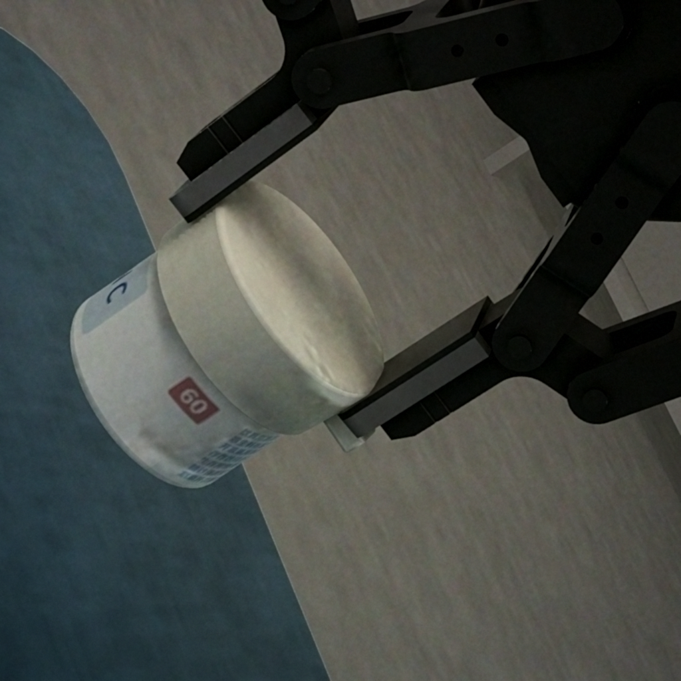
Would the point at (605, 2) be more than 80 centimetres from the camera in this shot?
no

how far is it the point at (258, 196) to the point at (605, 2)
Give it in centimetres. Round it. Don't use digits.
ten centimetres

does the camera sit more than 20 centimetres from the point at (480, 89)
yes

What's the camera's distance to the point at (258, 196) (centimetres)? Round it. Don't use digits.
forty-six centimetres

